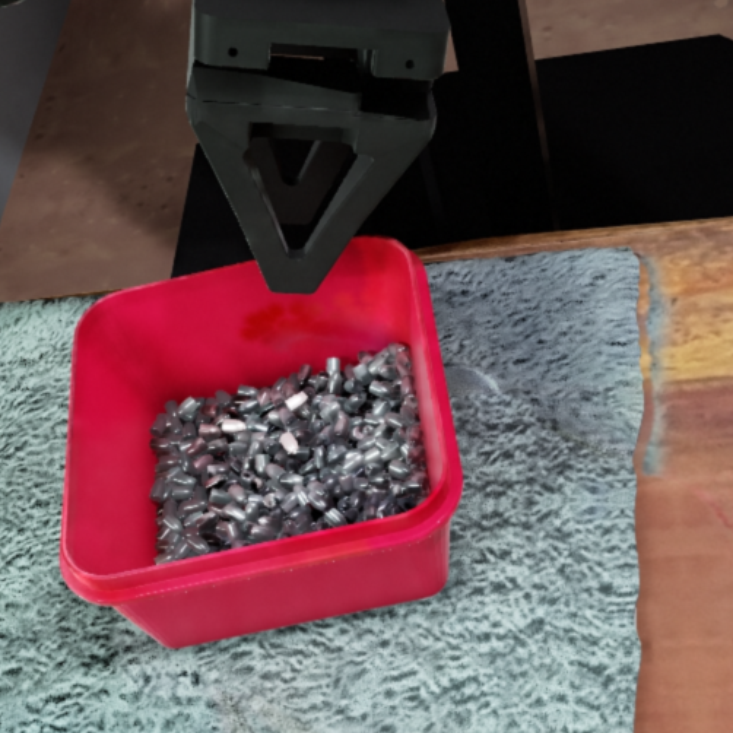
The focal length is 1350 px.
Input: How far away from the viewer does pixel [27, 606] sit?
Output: 44 centimetres
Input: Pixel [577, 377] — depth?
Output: 45 centimetres
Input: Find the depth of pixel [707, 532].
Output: 41 centimetres
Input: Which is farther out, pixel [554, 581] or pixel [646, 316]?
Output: Pixel [646, 316]
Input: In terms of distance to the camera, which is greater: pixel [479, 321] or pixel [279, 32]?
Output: Pixel [479, 321]
